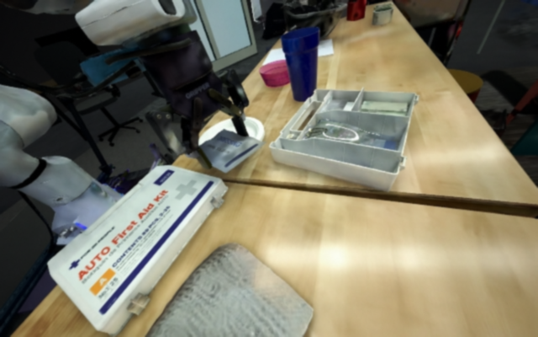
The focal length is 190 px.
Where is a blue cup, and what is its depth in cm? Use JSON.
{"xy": [294, 42], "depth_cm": 41.6}
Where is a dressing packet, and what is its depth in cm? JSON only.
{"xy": [219, 154], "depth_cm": 30.3}
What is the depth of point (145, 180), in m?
0.392
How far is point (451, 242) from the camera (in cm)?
22.0
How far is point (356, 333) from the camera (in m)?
0.183
